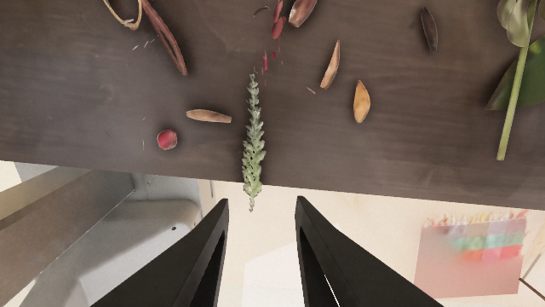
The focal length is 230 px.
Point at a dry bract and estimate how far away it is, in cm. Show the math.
Pixel: (197, 114)
Edge pixels: (186, 113), (231, 118)
Span in pixels = √((231 - 186)² + (118 - 113)²) = 45 px
Real span ≈ 2.9 cm
Depth = focal length × real span / span in pixels = 230 × 2.9 / 45 = 14.8 cm
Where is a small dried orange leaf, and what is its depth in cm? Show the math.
Pixel: (364, 105)
Edge pixels: (359, 122), (364, 86)
Span in pixels = √((364 - 359)² + (122 - 86)²) = 36 px
Real span ≈ 2.4 cm
Depth = focal length × real span / span in pixels = 230 × 2.4 / 36 = 15.3 cm
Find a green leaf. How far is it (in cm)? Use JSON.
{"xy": [520, 68], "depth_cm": 13.5}
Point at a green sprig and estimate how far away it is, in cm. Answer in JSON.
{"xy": [258, 170], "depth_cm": 16.2}
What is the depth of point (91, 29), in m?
0.134
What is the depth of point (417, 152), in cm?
16.8
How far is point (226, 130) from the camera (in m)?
0.156
